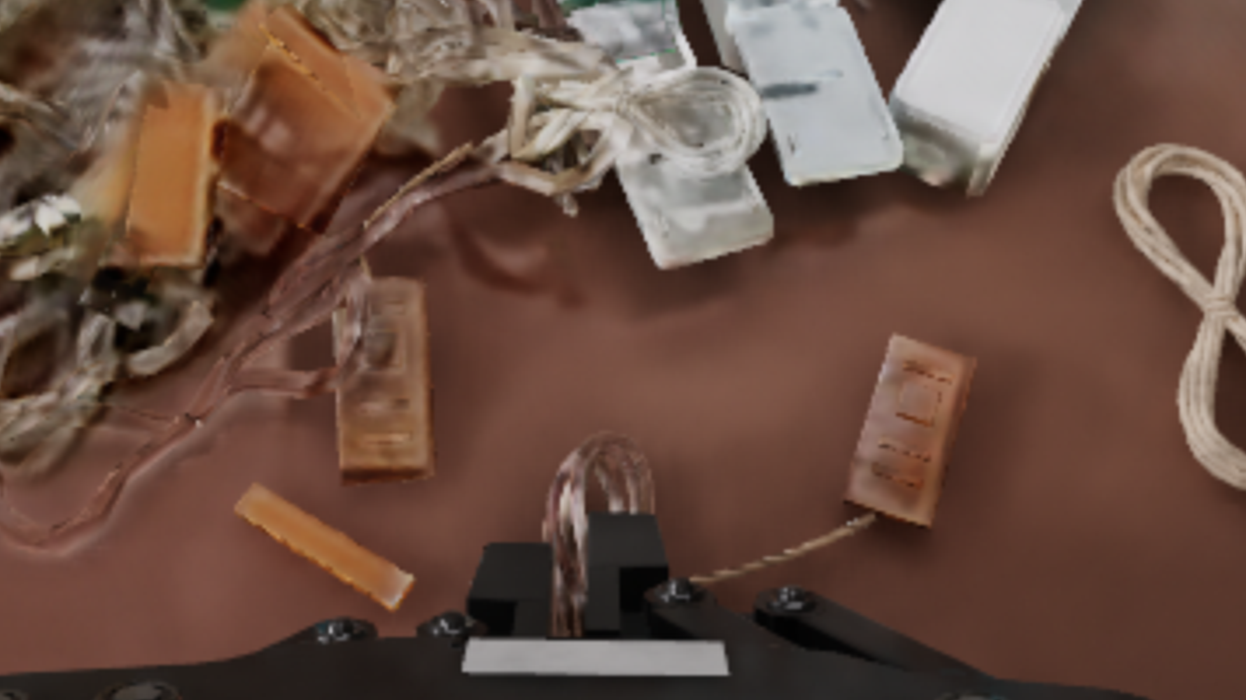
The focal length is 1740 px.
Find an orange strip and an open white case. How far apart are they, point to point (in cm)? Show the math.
Orange strip: pixel (271, 505), depth ≈ 20.0 cm
Open white case: pixel (768, 1), depth ≈ 24.5 cm
Difference in the image plane ≈ 8.7 cm
Depth difference = 24.5 - 20.0 = 4.5 cm
Straight-line distance = sqrt(difference in the image plane^2 + depth difference^2) = sqrt(8.7^2 + 4.5^2) = 9.8 cm
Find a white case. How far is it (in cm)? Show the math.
Location: (1020, 15)
Opposite edges: (938, 7), (1049, 62)
Size in the image = sqrt((1049 - 938)^2 + (62 - 7)^2) = 124 px
True size ≈ 1.6 cm
Distance from the camera = focal length * true size / size in the image = 1740 * 1.6 / 124 = 22.5 cm
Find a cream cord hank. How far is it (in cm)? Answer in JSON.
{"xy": [1244, 467], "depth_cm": 20.1}
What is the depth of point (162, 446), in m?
0.20
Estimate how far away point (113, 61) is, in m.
0.21
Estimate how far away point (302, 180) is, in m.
0.21
